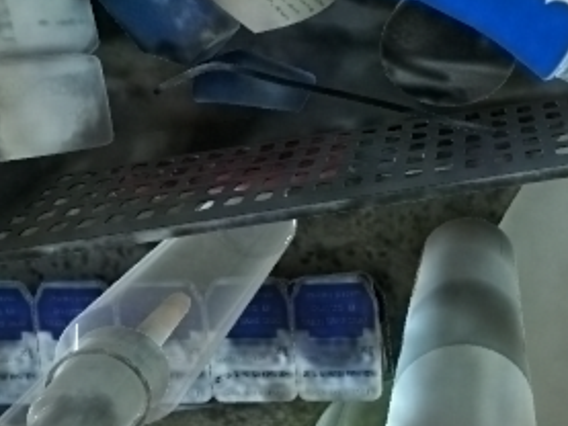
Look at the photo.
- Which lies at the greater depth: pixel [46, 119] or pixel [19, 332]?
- pixel [19, 332]
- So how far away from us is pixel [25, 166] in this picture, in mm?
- approximately 242 mm
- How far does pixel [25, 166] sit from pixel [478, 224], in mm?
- approximately 146 mm
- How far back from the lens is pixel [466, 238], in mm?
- approximately 212 mm
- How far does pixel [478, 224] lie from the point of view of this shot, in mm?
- approximately 223 mm
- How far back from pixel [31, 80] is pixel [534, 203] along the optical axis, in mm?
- approximately 111 mm
